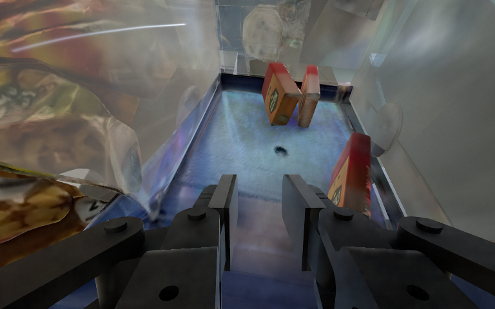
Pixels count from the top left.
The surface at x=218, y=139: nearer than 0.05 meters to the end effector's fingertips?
no

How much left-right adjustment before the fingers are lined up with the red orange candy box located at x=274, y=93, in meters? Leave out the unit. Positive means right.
0.019

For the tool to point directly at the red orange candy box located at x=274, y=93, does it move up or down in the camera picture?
up

